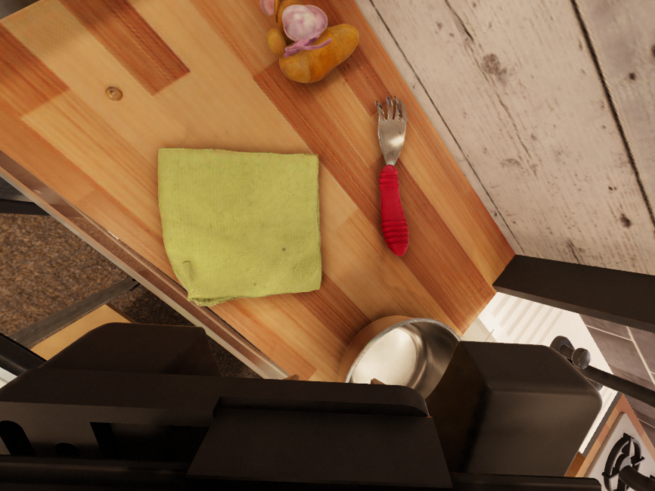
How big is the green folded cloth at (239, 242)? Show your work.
Real size ~ 10.1 cm
Edge pixels: (237, 151), (241, 297)
Size in the image = sqrt((241 - 237)**2 + (297 - 151)**2) = 146 px
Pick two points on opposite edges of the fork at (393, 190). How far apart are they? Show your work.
Real size ~ 13.2 cm
Edge pixels: (390, 99), (396, 254)
Size in the image = sqrt((396 - 390)**2 + (254 - 99)**2) = 155 px
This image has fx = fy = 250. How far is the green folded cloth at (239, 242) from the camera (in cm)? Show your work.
Depth = focal length * real size / size in the image = 250 * 10.1 / 146 = 17.3 cm
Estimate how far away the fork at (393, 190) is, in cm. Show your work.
Depth = focal length * real size / size in the image = 250 * 13.2 / 155 = 21.3 cm
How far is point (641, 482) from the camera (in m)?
0.225
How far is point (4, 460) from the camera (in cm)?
3.2
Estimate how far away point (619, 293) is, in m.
0.197
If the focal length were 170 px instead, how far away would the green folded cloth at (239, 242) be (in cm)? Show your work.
Depth = focal length * real size / size in the image = 170 * 10.1 / 146 = 11.8 cm
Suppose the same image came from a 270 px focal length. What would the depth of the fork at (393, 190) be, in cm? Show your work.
Depth = focal length * real size / size in the image = 270 * 13.2 / 155 = 23.0 cm
